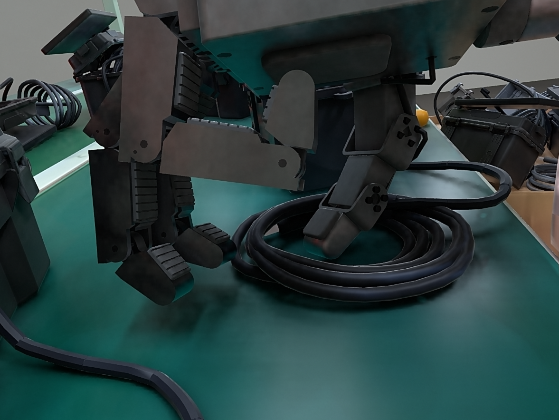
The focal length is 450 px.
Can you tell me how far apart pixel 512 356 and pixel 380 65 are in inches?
5.08

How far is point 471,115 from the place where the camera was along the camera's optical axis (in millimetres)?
861

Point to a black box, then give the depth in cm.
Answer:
(520, 146), 78.6 cm

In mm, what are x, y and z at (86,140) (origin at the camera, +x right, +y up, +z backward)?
(-294, 105, -689)

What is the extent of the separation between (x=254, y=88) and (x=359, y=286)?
110 millimetres

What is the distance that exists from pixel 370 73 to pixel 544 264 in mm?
129

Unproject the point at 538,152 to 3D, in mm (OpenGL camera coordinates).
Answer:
(459, 102, -809)

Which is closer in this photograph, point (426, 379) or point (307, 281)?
point (426, 379)

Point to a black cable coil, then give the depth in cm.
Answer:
[446, 268], 21.3 cm

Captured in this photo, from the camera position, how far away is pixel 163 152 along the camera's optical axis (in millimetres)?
165

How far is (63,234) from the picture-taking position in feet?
1.118

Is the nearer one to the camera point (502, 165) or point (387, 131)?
point (387, 131)

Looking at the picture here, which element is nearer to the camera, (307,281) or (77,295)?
(307,281)

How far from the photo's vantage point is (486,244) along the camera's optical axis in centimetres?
25.2

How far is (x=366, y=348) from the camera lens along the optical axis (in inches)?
7.37

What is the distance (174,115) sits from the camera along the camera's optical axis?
0.550 ft

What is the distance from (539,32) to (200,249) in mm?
172

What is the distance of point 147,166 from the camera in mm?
211

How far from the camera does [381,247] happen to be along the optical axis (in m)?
0.263
